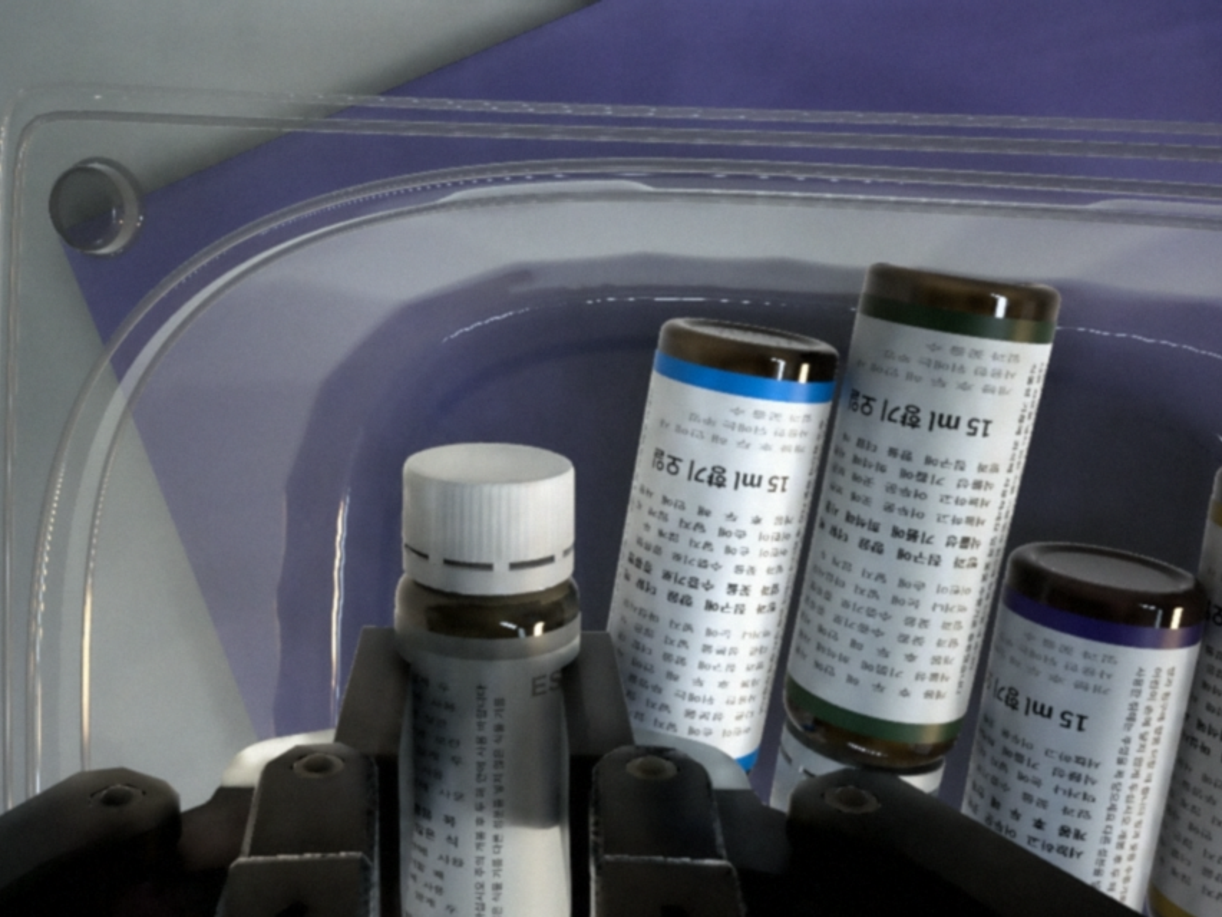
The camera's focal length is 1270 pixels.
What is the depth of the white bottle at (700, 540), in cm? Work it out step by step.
True size ≈ 2.3 cm
Edge pixels: (625, 525), (797, 561)
Apparent size = √((797 - 625)² + (561 - 525)²) = 176 px
Depth = focal length · true size / apparent size = 1270 · 2.3 / 176 = 16.6 cm
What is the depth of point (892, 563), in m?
0.158
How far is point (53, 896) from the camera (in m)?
0.111
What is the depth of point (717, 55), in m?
0.175
